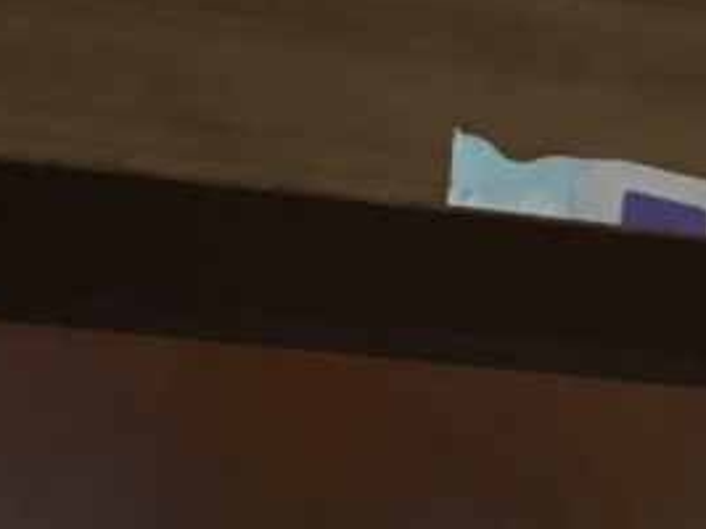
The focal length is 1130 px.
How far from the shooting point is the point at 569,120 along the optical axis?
12.47 inches

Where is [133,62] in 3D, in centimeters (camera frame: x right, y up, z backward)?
(-5.7, 5.3, -31.5)

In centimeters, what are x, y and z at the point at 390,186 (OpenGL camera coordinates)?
(1.0, 2.0, -29.2)

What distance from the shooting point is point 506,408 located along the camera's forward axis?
90 mm

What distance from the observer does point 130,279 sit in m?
0.084

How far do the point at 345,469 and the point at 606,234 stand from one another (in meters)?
0.031

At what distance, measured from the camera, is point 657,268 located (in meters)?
0.089

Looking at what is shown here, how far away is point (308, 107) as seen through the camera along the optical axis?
31.0 centimetres

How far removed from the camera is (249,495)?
103 mm

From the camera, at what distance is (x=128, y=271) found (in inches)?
3.32

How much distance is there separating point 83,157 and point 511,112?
0.376ft

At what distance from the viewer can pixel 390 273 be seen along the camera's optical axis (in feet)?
0.283

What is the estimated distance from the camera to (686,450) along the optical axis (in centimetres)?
9.4

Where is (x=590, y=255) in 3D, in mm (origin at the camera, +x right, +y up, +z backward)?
(19, 1, -89)
